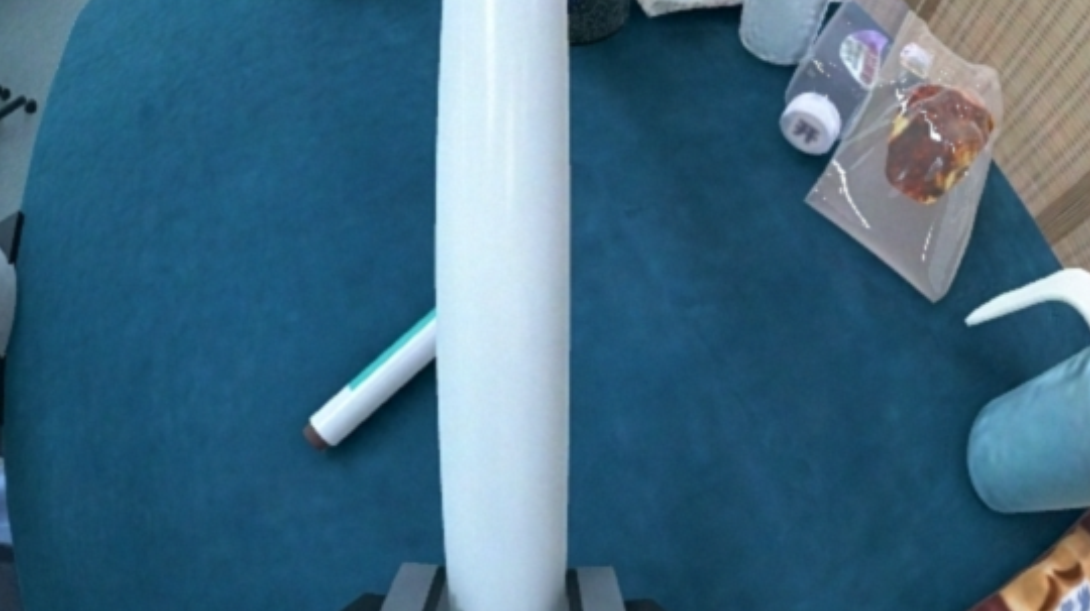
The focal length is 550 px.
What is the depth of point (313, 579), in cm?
20.2
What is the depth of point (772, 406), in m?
0.231
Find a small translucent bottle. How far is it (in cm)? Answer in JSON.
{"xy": [794, 1], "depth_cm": 27.7}
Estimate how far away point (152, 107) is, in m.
0.336
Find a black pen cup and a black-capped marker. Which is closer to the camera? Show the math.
Black pen cup: at (610, 15), depth ≈ 31.9 cm
Black-capped marker: at (499, 291), depth ≈ 5.7 cm
Comparison: 5.7 < 31.9
Closer to the camera: black-capped marker
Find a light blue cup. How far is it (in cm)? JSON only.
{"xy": [1052, 458], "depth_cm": 14.4}
